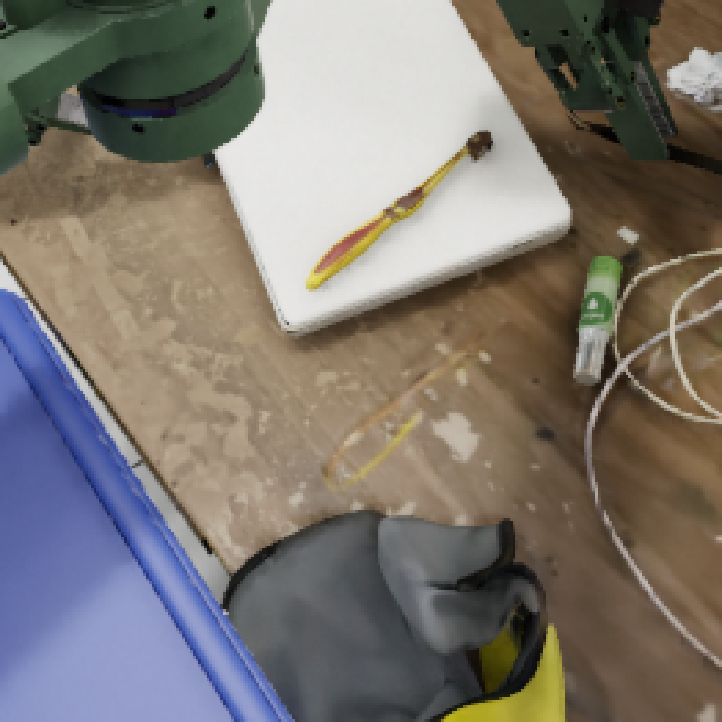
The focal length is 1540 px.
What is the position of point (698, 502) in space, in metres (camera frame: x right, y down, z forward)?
(0.188, 0.077, 0.919)

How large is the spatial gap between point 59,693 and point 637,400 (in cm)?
50.2

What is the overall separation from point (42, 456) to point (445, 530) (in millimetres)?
363

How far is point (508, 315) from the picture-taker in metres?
1.00

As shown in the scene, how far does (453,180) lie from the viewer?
3.330 feet

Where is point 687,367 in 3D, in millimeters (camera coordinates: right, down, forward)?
(193, 2, 963)

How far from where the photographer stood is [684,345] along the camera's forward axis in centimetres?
97.0

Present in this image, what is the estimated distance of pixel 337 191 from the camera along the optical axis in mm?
1026

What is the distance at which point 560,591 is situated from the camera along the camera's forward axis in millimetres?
904

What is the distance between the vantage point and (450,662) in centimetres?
87.8

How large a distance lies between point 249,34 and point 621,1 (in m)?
0.38

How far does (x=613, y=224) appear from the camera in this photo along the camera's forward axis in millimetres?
1021

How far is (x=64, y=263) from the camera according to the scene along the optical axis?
1.07 metres

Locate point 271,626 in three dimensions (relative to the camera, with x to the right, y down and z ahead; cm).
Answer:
(-5.3, 15.1, 91.0)

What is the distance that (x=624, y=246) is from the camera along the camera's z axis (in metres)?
1.01
